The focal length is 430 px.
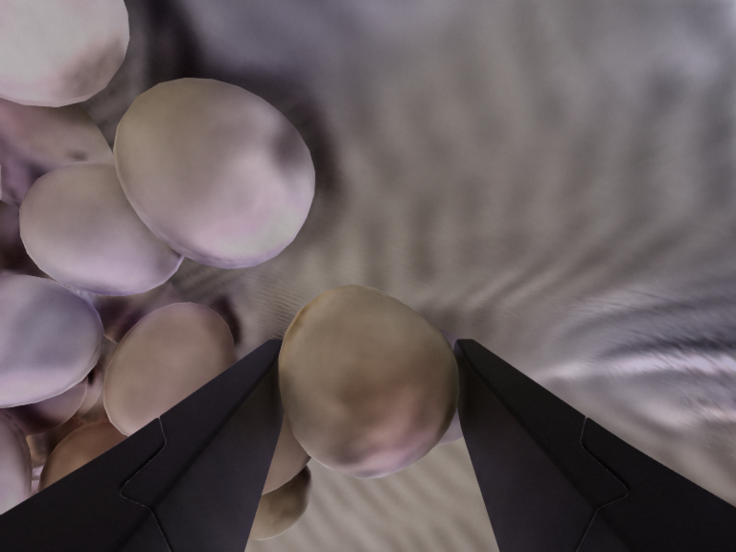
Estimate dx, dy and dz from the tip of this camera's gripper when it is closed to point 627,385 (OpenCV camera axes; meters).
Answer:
(0.081, 0.018, 0.037)

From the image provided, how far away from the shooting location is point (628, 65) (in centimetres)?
6.9

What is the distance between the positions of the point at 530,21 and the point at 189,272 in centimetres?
12.2

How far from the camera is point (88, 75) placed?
0.072m

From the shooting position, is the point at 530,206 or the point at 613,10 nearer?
the point at 613,10

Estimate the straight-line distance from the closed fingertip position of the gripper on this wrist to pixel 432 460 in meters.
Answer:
0.111

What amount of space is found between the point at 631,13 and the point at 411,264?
0.220ft

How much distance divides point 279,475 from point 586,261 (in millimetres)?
114

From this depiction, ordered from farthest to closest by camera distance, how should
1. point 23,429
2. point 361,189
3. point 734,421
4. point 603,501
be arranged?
point 23,429 → point 734,421 → point 361,189 → point 603,501

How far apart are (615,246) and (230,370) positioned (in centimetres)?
8.5

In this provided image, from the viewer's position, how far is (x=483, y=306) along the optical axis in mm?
134

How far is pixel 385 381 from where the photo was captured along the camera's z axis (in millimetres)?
78

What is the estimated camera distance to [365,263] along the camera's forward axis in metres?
0.118

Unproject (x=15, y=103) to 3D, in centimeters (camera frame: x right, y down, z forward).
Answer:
(-8.3, -4.1, 10.2)

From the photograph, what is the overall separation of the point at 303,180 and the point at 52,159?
72 millimetres

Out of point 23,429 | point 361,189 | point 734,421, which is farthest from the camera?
point 23,429

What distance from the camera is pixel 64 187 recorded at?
3.42 inches

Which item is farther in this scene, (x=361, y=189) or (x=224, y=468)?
(x=361, y=189)

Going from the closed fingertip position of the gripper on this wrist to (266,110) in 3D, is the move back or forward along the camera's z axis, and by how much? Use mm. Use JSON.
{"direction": "back", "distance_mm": 21}

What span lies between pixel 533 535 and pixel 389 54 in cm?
8.1

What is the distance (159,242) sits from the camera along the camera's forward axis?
3.70 inches

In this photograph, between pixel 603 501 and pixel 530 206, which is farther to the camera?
pixel 530 206

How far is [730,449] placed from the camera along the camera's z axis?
0.128m

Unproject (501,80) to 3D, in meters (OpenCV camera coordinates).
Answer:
(0.023, -0.034, 0.075)

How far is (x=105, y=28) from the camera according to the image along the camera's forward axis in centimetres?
7.1

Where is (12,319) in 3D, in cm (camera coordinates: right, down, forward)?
(-7.9, 1.0, 9.7)

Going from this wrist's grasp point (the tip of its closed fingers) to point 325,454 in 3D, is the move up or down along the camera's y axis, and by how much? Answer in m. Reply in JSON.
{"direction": "down", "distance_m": 0.018}
